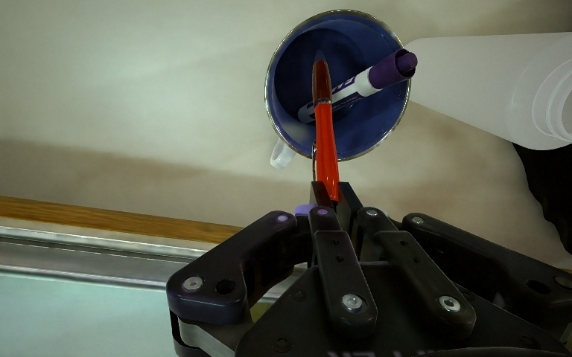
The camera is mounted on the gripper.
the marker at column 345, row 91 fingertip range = 3.3 inches
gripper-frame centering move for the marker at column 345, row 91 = right: 0.8 inches; up: 2.2 inches
